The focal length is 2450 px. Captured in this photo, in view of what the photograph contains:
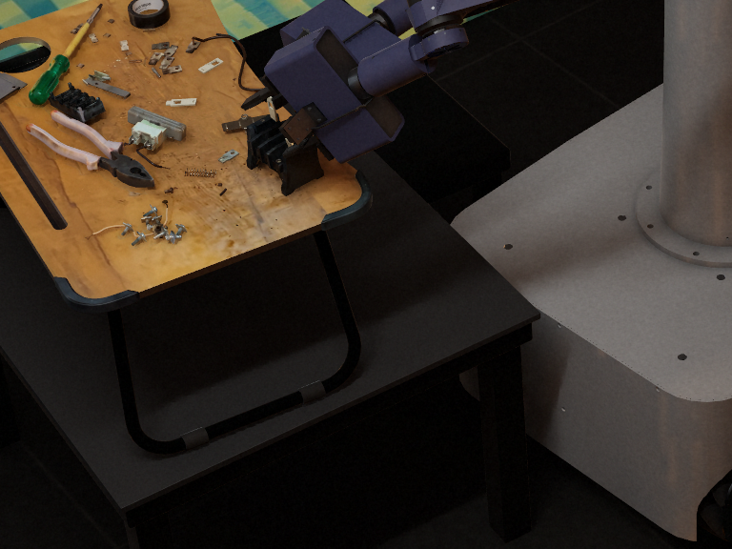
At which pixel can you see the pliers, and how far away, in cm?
[111,150], 302.0 cm

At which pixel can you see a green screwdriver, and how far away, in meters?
(58,64), 3.163 meters

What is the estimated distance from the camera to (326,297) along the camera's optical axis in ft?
10.596

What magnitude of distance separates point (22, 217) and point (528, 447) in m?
0.951

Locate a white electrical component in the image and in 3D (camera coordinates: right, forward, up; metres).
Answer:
(149, 129), at (-0.268, 3.029, 0.179)

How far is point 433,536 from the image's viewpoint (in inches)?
136.04

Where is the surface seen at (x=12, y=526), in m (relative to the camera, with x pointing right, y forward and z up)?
(-0.509, 3.541, -0.364)

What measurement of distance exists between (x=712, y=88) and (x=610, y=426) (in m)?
0.480

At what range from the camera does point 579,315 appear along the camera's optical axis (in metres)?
3.299

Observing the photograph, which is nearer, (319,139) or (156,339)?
(319,139)

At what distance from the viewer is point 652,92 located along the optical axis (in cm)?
366.3

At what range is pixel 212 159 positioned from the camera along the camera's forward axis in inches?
118.75

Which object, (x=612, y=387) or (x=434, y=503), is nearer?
(x=612, y=387)

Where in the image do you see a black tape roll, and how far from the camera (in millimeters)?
[163,6], 3245 millimeters

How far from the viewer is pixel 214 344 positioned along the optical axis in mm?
3178

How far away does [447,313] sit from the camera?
3186 mm

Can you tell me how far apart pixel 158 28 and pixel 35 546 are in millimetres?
786

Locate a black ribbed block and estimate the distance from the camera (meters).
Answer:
[73, 103], 3.098 meters

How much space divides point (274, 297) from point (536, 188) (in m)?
0.482

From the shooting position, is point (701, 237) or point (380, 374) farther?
point (701, 237)

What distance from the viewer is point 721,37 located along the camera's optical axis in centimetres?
315.2

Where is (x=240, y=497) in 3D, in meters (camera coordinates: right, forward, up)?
(-0.181, 3.547, -0.322)
